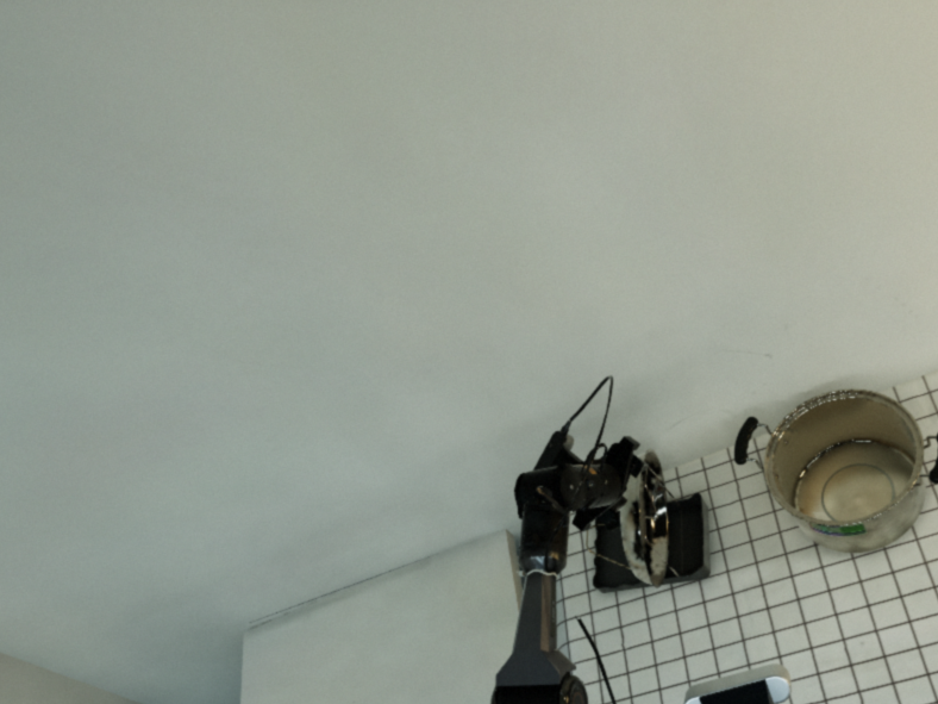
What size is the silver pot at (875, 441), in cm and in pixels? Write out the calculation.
Physical size ~ 24.2 cm
Edges: (776, 426), (922, 509)
Size in pixels = sqrt((922 - 776)**2 + (509 - 426)**2) = 168 px
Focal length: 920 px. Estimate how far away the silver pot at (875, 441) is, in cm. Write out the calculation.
Distance = focal length * physical size / size in pixels = 920 * 24.2 / 168 = 132.5 cm
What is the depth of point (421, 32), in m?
0.924
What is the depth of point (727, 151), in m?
1.089
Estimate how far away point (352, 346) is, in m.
1.263
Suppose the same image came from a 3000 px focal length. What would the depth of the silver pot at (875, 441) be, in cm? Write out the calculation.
Distance = focal length * physical size / size in pixels = 3000 * 24.2 / 168 = 432.1 cm
